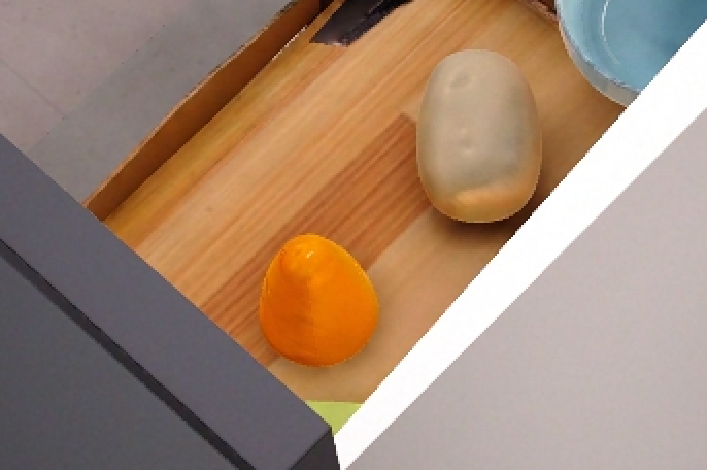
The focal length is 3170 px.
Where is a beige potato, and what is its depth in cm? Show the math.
Location: (468, 159)
Endpoints: (479, 49), (479, 222)
Size in pixels = 222 - 49 = 173 px
True size ≈ 5.5 cm
Distance from the camera = focal length · true size / size in pixels = 3170 · 5.5 / 173 = 100.8 cm
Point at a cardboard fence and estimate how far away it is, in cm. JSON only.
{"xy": [233, 71], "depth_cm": 102.5}
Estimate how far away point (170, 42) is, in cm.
165.3
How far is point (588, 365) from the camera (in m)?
0.629
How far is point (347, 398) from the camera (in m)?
0.989
